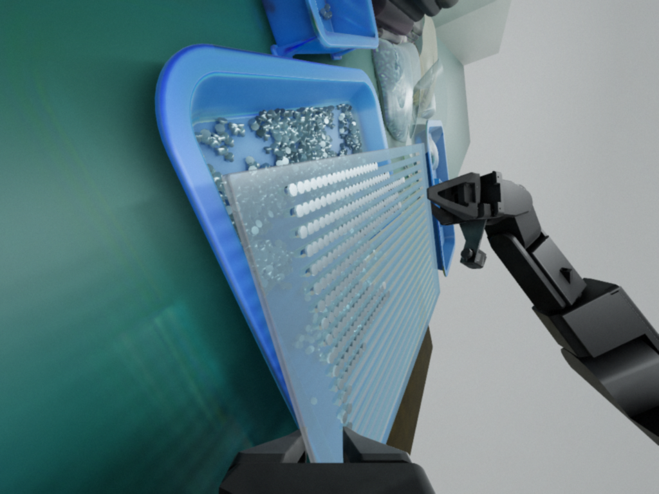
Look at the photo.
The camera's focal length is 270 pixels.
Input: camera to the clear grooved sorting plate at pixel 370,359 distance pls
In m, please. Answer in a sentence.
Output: The camera is separated from the clear grooved sorting plate at pixel 370,359 by 0.204 metres.
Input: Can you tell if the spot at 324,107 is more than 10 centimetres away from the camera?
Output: yes
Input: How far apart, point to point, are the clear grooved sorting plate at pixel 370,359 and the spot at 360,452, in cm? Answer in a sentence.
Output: The vector from the clear grooved sorting plate at pixel 370,359 to the spot at 360,452 has a length of 10.2 centimetres.
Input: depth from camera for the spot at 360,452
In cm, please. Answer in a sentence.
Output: Seen from the camera, the spot at 360,452 lies at a depth of 10.3 centimetres.
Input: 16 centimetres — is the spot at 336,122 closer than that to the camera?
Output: no
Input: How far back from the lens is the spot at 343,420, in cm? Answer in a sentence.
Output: The depth of the spot at 343,420 is 16.5 centimetres.
